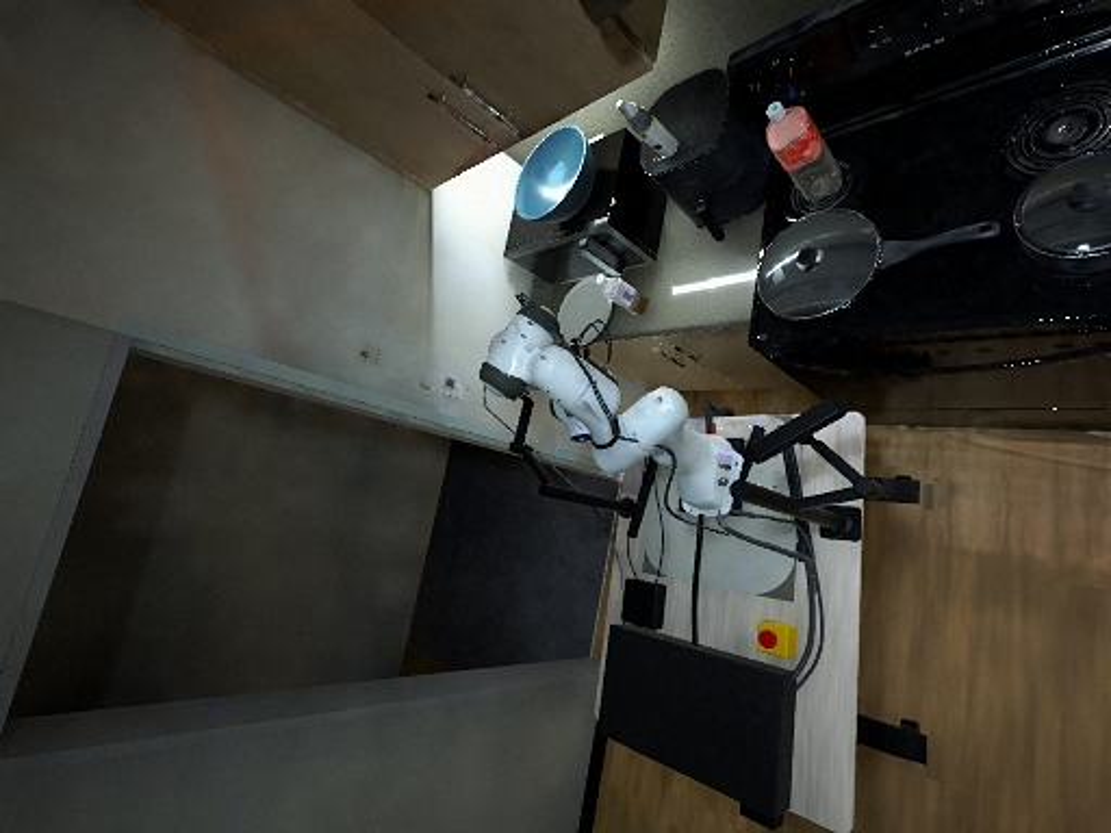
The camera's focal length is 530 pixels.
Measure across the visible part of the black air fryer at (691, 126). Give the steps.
Actual size ≈ 31.4 cm
Edges: (671, 86), (722, 188)
Size in pixels = √((722 - 671)² + (188 - 86)²) = 114 px
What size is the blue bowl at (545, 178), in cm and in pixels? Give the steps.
Actual size ≈ 28.7 cm
Edges: (536, 221), (581, 130)
Size in pixels = √((581 - 536)² + (221 - 130)²) = 102 px
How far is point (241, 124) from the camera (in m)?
1.31
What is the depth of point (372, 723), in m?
1.58
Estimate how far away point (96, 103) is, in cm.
111.5
